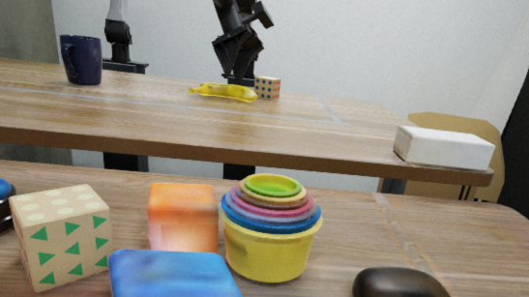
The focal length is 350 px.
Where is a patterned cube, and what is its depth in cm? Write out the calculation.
Location: (68, 240)
Endpoints: (55, 188), (74, 280)
Size in the image = √((74 − 55)² + (280 − 188)²) = 94 px
True size ≈ 7.7 cm
Distance = focal length × true size / size in the image = 350 × 7.7 / 94 = 28.7 cm
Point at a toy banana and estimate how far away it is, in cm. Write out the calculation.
Location: (205, 89)
Endpoints: (197, 87), (257, 95)
Size in the image = √((257 − 197)² + (95 − 87)²) = 61 px
True size ≈ 15.5 cm
Distance = focal length × true size / size in the image = 350 × 15.5 / 61 = 88.9 cm
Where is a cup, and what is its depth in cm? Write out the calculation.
Location: (77, 57)
Endpoints: (80, 35), (80, 85)
Size in the image = 85 − 35 = 50 px
True size ≈ 10.9 cm
Distance = focal length × true size / size in the image = 350 × 10.9 / 50 = 76.3 cm
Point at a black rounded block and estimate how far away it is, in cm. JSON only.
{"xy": [393, 286], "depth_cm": 27.5}
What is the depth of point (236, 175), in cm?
156.0
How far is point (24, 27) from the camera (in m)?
1.568
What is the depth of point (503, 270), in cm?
37.2
